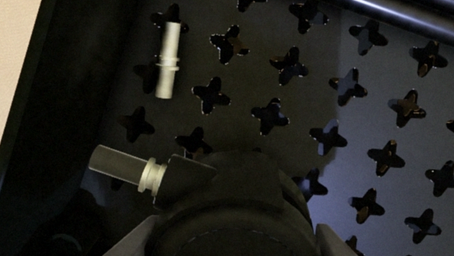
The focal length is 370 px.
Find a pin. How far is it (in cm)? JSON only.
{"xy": [164, 92], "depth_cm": 14.5}
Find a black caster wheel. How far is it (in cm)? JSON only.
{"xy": [241, 225], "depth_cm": 8.2}
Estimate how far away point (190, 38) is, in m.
0.150
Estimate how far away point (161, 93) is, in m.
0.144
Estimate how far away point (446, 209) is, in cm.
15.6
